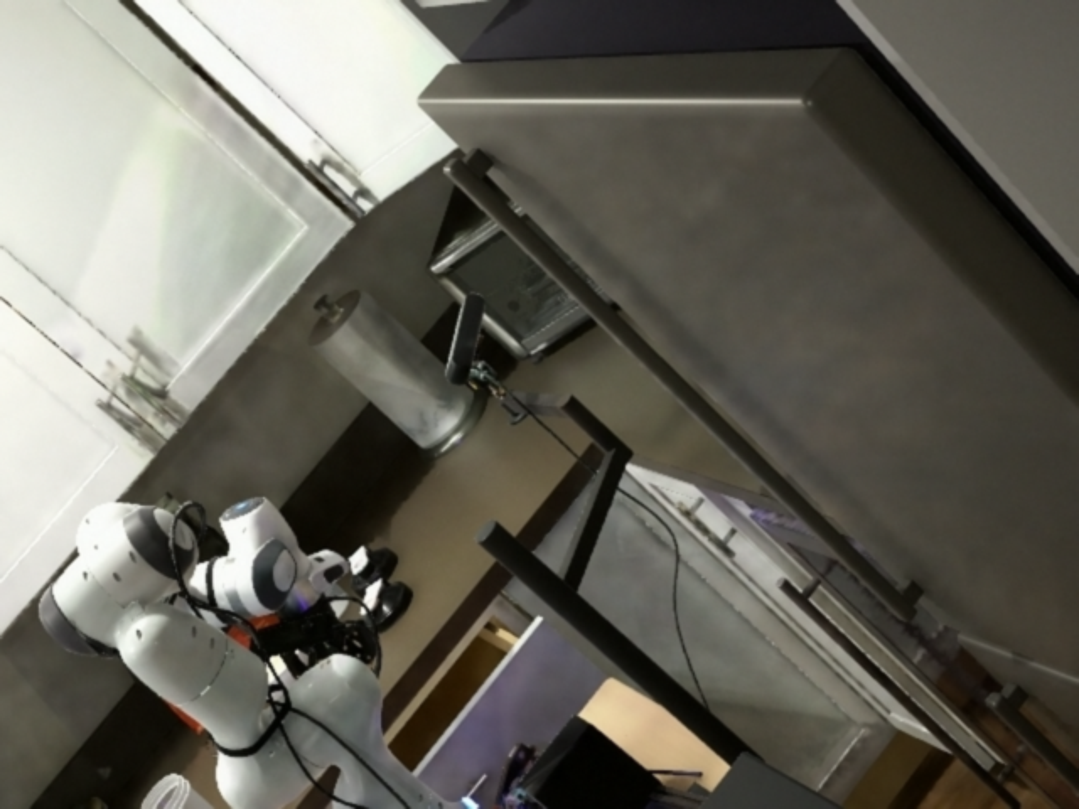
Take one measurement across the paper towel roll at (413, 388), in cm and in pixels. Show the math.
True span ≈ 28.8 cm
Edge pixels: (338, 318), (455, 427)
Span in pixels = √((455 − 338)² + (427 − 318)²) = 160 px
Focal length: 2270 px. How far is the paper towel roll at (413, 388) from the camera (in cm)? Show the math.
Distance = focal length × true span ÷ span in pixels = 2270 × 28.8 ÷ 160 = 408.6 cm
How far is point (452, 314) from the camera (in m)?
4.153
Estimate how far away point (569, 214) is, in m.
2.369
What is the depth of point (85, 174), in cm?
354.7
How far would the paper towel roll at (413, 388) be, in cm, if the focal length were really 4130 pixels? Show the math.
Distance = focal length × true span ÷ span in pixels = 4130 × 28.8 ÷ 160 = 743.4 cm
